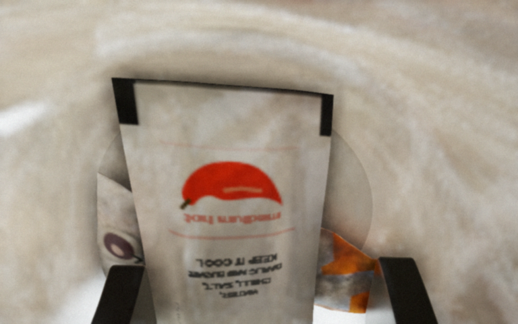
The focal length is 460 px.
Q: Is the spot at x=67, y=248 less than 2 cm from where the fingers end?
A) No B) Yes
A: A) No
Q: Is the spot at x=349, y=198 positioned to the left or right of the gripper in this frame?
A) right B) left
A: A) right
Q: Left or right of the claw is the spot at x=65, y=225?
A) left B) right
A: A) left
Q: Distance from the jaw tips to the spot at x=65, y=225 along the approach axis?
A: 1.1 cm.
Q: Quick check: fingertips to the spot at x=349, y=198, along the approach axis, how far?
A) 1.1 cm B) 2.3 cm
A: A) 1.1 cm
